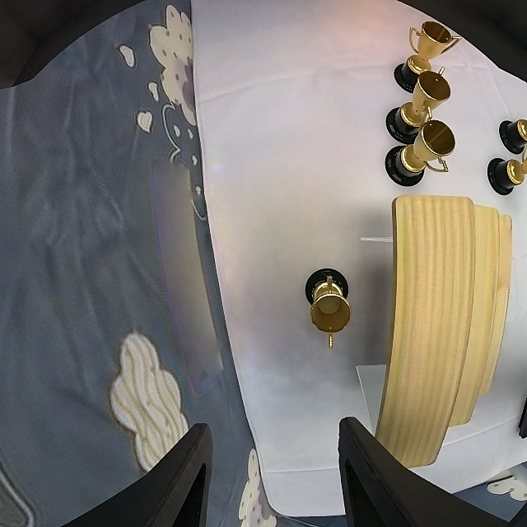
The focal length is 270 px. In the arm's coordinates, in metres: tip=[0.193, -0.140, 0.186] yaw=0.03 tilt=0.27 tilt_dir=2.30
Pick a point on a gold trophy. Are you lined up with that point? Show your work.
Gold trophy: at (334, 305)
Spot straight below the gripper: (305, 300)
Gap right in the image ≈ 0.029 m
Gap up in the image ≈ 0.008 m
Image right, in the arm's axes = (cos(yaw), sin(yaw)) = (cos(0.03), sin(0.03)) = (1.000, 0.030)
Image up, in the arm's axes = (-sin(yaw), cos(yaw)) = (-0.030, 1.000)
Move = gap right × image right + gap up × image up = 0.029 × (1.000, 0.030) + 0.008 × (-0.030, 1.000) = (0.029, 0.009) m
Target = tip + move = (0.193, -0.140) + (0.029, 0.009) = (0.222, -0.131) m
Distance to move = √(0.029² + 0.009²) = 0.030 m
Lined up (within 0.02 m)? 0.030 ≥ 0.02, so no
